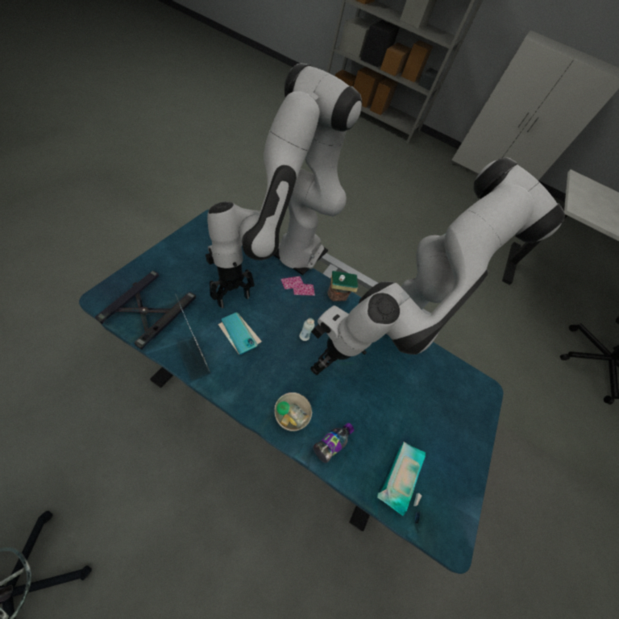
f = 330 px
A string stretched from the light blue smartphone seen at (235, 324) to the purple-capped drink bottle seen at (334, 441) would measure 52 centimeters.
The camera's distance to the spot at pixel (345, 88) comes out to 82 centimeters.
The estimated distance from the clear stand seen at (194, 356) to the spot at pixel (317, 482) is 96 centimeters.
From where the picture was taken, the spot at pixel (168, 383) is about 173 centimeters away.
